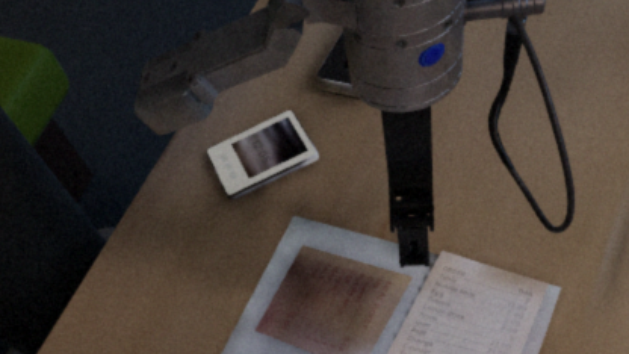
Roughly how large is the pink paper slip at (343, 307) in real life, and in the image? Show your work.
True size ≈ 8.9 cm
Opposite edges: (281, 282), (386, 325)
Size in pixels = √((386 - 281)² + (325 - 282)²) = 113 px
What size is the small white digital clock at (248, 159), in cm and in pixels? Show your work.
True size ≈ 8.7 cm
Opposite edges: (217, 175), (306, 133)
Size in pixels = √((306 - 217)² + (175 - 133)²) = 98 px
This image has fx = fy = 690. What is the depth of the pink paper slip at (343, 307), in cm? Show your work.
Depth = focal length × true size / size in pixels = 690 × 8.9 / 113 = 54.3 cm
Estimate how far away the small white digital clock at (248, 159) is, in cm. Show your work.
Depth = focal length × true size / size in pixels = 690 × 8.7 / 98 = 61.3 cm
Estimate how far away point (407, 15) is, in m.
0.295
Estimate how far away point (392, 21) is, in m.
0.298
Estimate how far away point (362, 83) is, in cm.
34.4
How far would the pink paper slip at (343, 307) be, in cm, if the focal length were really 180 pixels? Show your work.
Depth = focal length × true size / size in pixels = 180 × 8.9 / 113 = 14.2 cm
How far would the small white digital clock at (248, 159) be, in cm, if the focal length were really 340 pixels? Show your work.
Depth = focal length × true size / size in pixels = 340 × 8.7 / 98 = 30.2 cm
